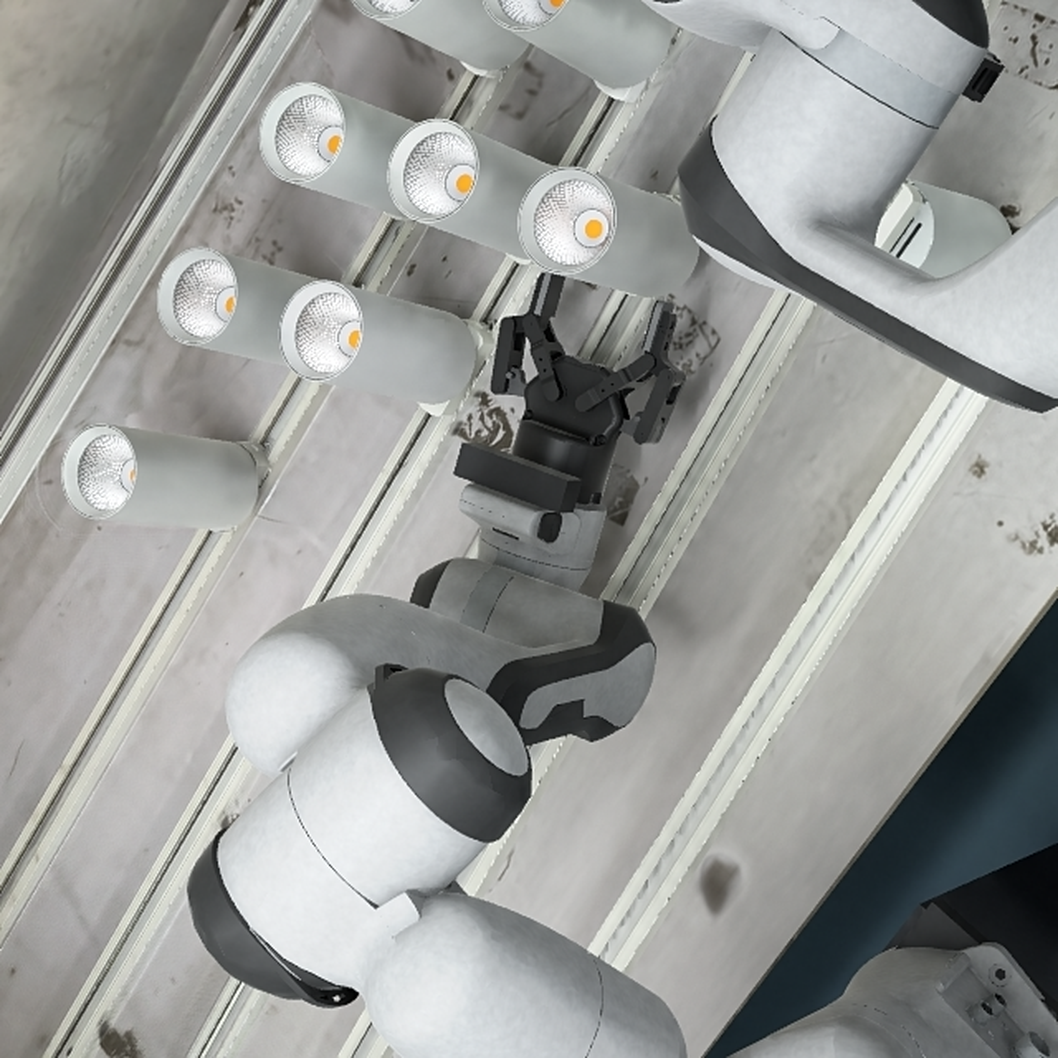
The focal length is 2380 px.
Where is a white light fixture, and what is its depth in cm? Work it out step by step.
Position in the image: (627, 223)
Opposite edges: (594, 283), (623, 183)
Size in pixels = √((623 − 594)² + (283 − 183)²) = 104 px
True size ≈ 7.3 cm
Depth = focal length × true size / size in pixels = 2380 × 7.3 / 104 = 167.1 cm
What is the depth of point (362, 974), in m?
1.311
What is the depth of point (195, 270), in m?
1.846
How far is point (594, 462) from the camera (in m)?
1.756
